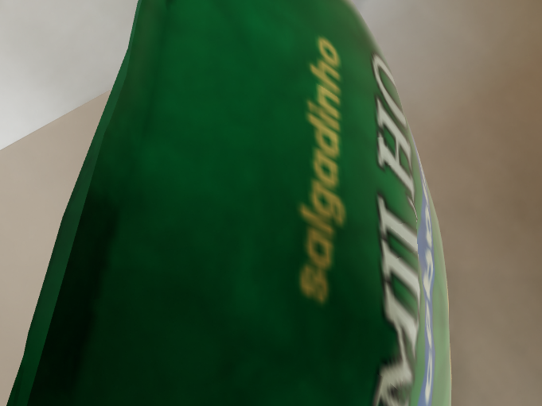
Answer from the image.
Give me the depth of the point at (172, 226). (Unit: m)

About 0.110 m.

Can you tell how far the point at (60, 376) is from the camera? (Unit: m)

About 0.088 m.

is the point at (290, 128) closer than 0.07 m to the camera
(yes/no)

No.

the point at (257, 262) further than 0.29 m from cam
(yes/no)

No.

